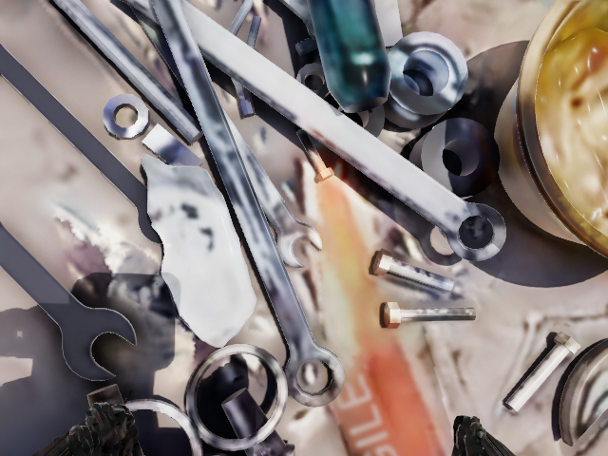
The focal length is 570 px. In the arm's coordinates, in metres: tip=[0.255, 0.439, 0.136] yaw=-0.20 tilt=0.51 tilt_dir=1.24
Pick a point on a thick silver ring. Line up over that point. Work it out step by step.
Thick silver ring: at (428, 56)
Going straight down, the gripper lands at: (274, 336)
Offset right in the picture ≈ 0.061 m
Offset up in the picture ≈ 0.129 m
Picture right, in the arm's axes = (cos(yaw), sin(yaw)) = (cos(-0.20), sin(-0.20)) = (0.980, -0.199)
Picture up, in the arm's axes = (-sin(yaw), cos(yaw)) = (0.199, 0.980)
Move = offset right · picture right + offset up · picture up = 0.061 · (0.980, -0.199) + 0.129 · (0.199, 0.980) = (0.085, 0.114) m
Target = tip + move = (0.255, 0.439) + (0.085, 0.114) = (0.340, 0.553) m
Length of the move = √(0.085² + 0.114²) = 0.142 m
Lined up before moving (within 0.02 m)? 0.142 ≥ 0.02, so no
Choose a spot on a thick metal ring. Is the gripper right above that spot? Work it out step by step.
Thick metal ring: at (473, 136)
Going straight down, the gripper lands at: (274, 336)
Offset right in the picture ≈ 0.081 m
Offset up in the picture ≈ 0.093 m
Picture right, in the arm's axes = (cos(yaw), sin(yaw)) = (cos(-0.20), sin(-0.20)) = (0.980, -0.199)
Picture up, in the arm's axes = (-sin(yaw), cos(yaw)) = (0.199, 0.980)
Move = offset right · picture right + offset up · picture up = 0.081 · (0.980, -0.199) + 0.093 · (0.199, 0.980) = (0.098, 0.075) m
Target = tip + move = (0.255, 0.439) + (0.098, 0.075) = (0.353, 0.514) m
Length of the move = √(0.098² + 0.075²) = 0.123 m
Lined up (within 0.02 m)? 0.123 ≥ 0.02, so no
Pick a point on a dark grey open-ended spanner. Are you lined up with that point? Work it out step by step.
Dark grey open-ended spanner: at (83, 321)
Going straight down, the gripper lands at: (274, 336)
Offset right in the picture ≈ -0.082 m
Offset up in the picture ≈ 0.004 m
Picture right, in the arm's axes = (cos(yaw), sin(yaw)) = (cos(-0.20), sin(-0.20)) = (0.980, -0.199)
Picture up, in the arm's axes = (-sin(yaw), cos(yaw)) = (0.199, 0.980)
Move = offset right · picture right + offset up · picture up = -0.082 · (0.980, -0.199) + 0.004 · (0.199, 0.980) = (-0.080, 0.020) m
Target = tip + move = (0.255, 0.439) + (-0.080, 0.020) = (0.175, 0.459) m
Length of the move = √((-0.080)² + 0.020²) = 0.082 m
Lined up (within 0.02 m)? 0.082 ≥ 0.02, so no
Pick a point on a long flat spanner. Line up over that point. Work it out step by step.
Long flat spanner: at (367, 153)
Going straight down, the gripper lands at: (274, 336)
Offset right in the picture ≈ 0.034 m
Offset up in the picture ≈ 0.082 m
Picture right, in the arm's axes = (cos(yaw), sin(yaw)) = (cos(-0.20), sin(-0.20)) = (0.980, -0.199)
Picture up, in the arm's axes = (-sin(yaw), cos(yaw)) = (0.199, 0.980)
Move = offset right · picture right + offset up · picture up = 0.034 · (0.980, -0.199) + 0.082 · (0.199, 0.980) = (0.050, 0.074) m
Target = tip + move = (0.255, 0.439) + (0.050, 0.074) = (0.305, 0.513) m
Length of the move = √(0.050² + 0.074²) = 0.089 m
Lined up before moving (within 0.02 m)? 0.089 ≥ 0.02, so no
